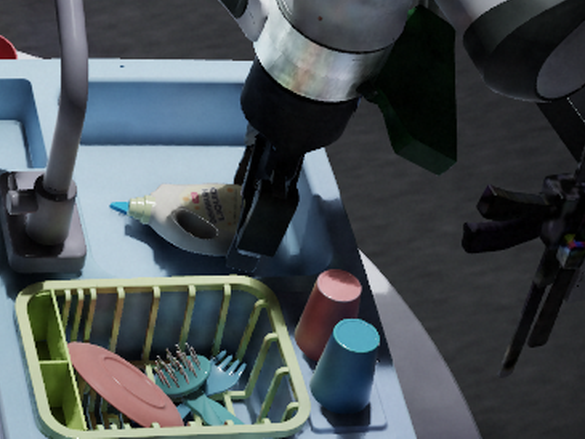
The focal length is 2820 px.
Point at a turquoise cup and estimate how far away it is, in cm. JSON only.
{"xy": [358, 350], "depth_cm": 180.8}
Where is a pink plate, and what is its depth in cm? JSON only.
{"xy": [127, 394], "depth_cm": 181.5}
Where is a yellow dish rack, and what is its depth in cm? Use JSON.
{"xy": [47, 356], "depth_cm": 188.2}
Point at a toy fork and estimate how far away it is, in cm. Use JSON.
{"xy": [218, 382], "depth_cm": 190.9}
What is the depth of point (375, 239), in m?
3.706
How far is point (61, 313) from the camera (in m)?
1.886
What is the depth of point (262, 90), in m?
1.891
